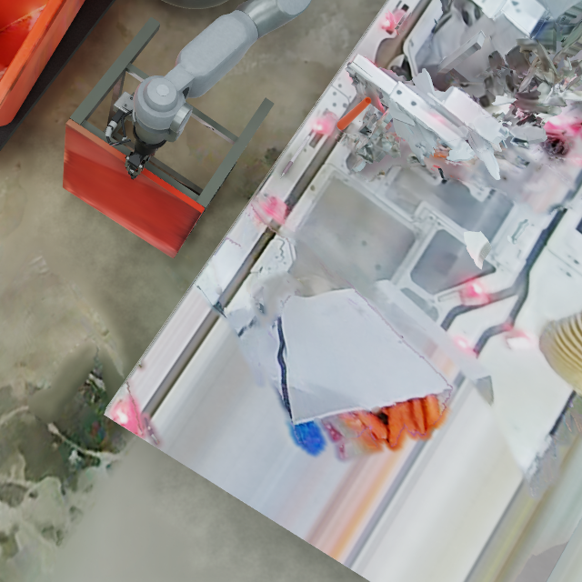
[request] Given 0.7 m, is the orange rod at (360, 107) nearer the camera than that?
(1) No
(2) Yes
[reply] 1
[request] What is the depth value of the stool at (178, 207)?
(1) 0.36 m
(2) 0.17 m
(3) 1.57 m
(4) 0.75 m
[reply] 3
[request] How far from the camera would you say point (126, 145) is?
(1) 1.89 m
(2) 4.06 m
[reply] 1
